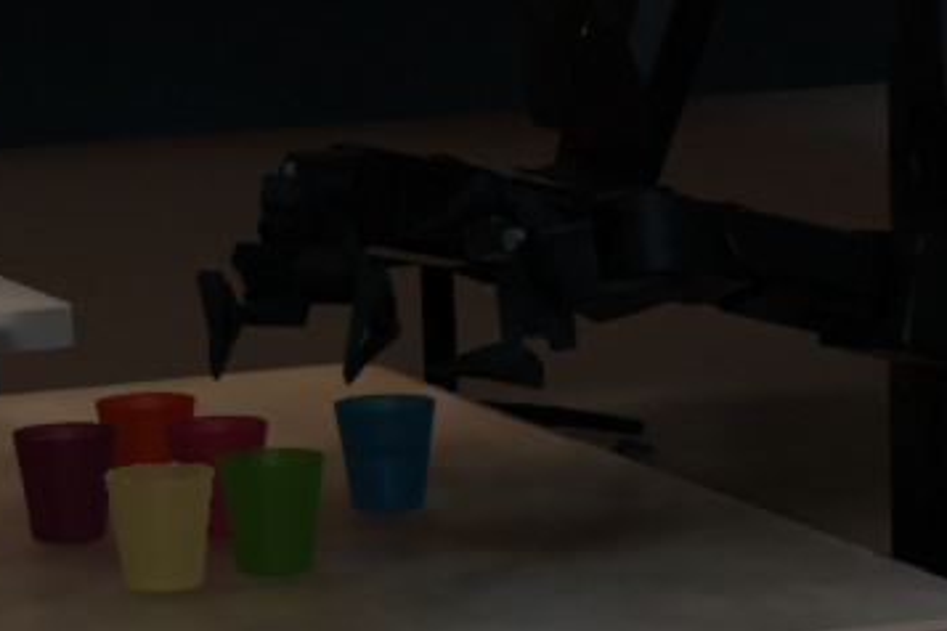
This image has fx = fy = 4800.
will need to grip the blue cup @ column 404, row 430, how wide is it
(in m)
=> 0.07 m
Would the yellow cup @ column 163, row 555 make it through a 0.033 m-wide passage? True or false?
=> false
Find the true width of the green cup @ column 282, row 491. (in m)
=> 0.07 m
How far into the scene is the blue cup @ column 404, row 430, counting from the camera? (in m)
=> 3.68 m
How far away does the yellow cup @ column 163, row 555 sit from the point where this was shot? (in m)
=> 3.42 m
